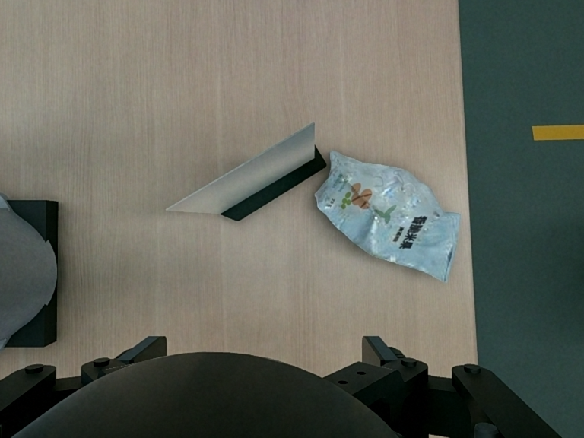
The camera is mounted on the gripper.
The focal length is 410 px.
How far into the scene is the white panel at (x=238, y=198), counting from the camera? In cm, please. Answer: 45.5 centimetres
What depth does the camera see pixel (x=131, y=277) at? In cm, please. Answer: 49.8 centimetres
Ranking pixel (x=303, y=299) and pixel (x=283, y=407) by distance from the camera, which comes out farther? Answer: pixel (x=303, y=299)
